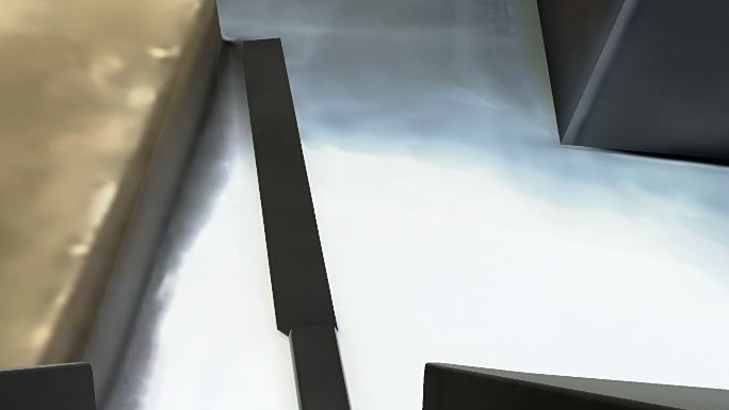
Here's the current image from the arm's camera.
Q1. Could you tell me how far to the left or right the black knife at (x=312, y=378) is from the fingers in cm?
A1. 0.8 cm to the right

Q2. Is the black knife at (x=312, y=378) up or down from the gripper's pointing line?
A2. down

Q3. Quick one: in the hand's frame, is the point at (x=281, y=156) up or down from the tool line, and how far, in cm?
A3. 3.1 cm up

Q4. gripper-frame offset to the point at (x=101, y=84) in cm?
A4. 8.7 cm to the left, 6.4 cm up, 17.7 cm forward

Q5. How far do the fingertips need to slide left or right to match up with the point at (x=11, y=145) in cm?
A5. 11.6 cm to the left

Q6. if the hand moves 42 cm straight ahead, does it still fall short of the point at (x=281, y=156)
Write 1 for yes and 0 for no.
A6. 0

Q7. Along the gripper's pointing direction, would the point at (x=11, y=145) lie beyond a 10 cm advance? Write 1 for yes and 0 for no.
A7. 1

